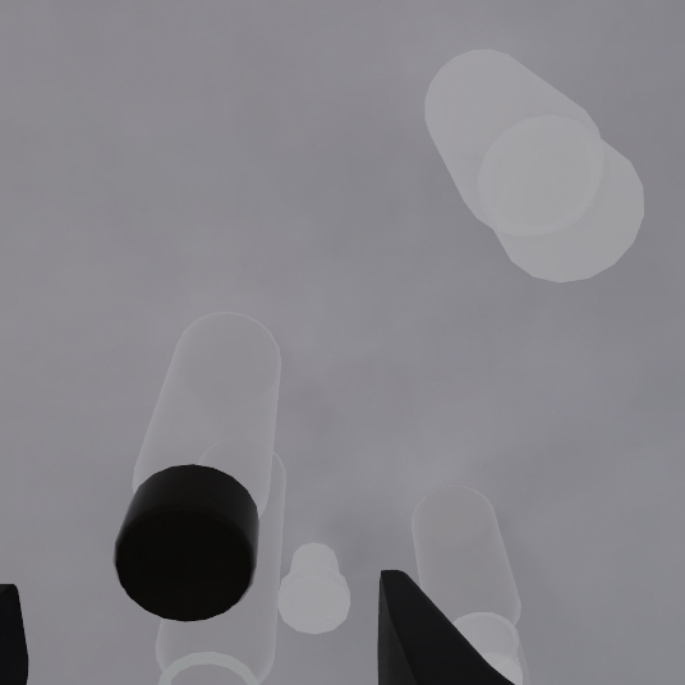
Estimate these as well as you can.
Seen from the camera, the small whitish vial located at <545, 161> lies at a depth of 0.109 meters.
Seen from the camera, the black capped vial located at <216, 398> lies at a depth of 0.155 meters.
Seen from the camera, the clear bottle located at <461, 555> lies at a depth of 0.183 meters.
Seen from the camera, point <234, 592> lies at a depth of 0.133 meters.
Seen from the camera, point <147, 490> lies at a depth of 0.134 meters.
Seen from the camera, point <470, 656> lies at a depth of 0.089 meters.
The distance between the camera and point <196, 497> comes out to 0.129 meters.
The depth of point <0, 591> is 0.116 meters.
